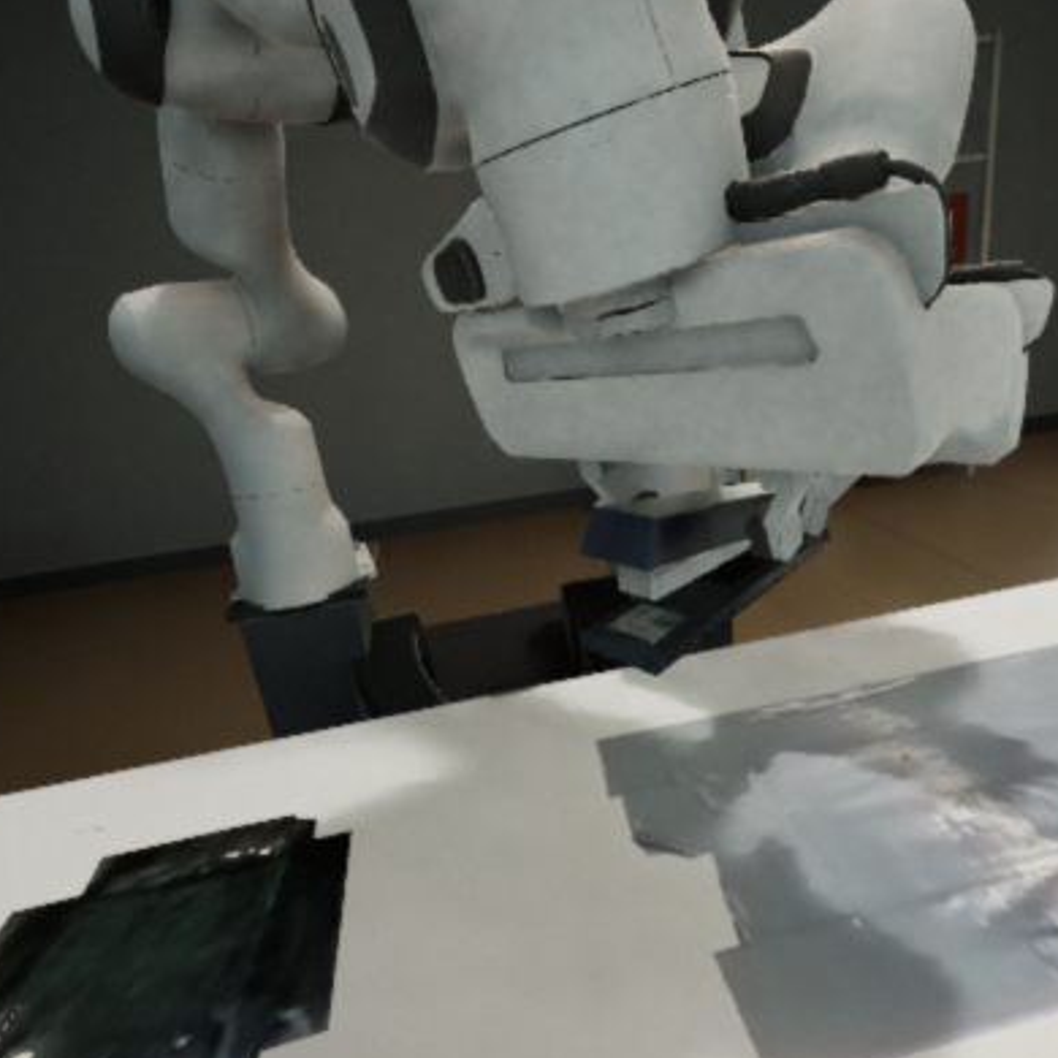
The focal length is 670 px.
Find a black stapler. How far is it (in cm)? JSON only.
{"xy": [676, 557], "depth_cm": 26.7}
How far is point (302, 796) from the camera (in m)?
0.357
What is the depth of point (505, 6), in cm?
18.1
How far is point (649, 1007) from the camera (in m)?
0.227
